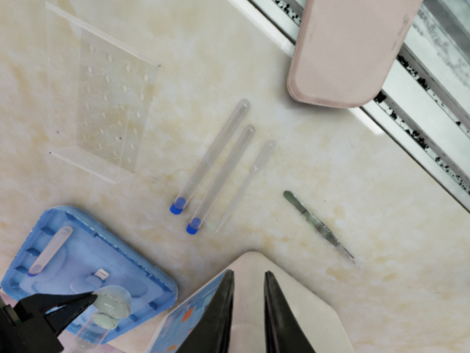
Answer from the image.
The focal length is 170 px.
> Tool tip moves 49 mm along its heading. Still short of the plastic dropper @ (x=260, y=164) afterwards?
Yes
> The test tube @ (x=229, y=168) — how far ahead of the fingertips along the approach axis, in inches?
Around 4.3 in
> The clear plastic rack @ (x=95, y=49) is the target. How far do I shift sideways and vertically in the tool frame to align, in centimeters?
Left 13.1 cm, up 13.3 cm
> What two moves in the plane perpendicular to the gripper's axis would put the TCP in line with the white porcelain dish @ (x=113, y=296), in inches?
Left 7.4 in, down 6.0 in
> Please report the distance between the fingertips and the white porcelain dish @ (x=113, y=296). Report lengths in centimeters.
Around 25.1 cm
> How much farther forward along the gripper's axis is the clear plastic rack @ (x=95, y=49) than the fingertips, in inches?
Around 3.8 in
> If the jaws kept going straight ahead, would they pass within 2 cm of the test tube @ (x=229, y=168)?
No
